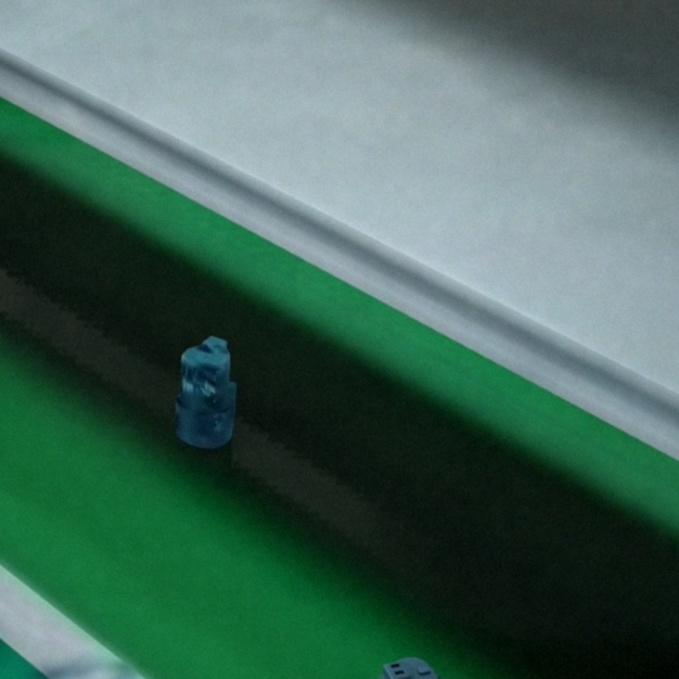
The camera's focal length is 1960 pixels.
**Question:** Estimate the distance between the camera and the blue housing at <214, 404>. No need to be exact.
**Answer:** 5 feet

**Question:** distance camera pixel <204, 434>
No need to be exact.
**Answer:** 5 feet

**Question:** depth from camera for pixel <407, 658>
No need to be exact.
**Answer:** 4 feet

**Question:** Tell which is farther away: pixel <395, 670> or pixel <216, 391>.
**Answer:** Pixel <216, 391>

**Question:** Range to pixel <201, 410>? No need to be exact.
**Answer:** 5 feet

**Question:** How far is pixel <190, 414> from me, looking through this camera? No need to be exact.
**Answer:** 5 feet

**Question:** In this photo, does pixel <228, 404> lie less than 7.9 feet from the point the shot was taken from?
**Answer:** Yes

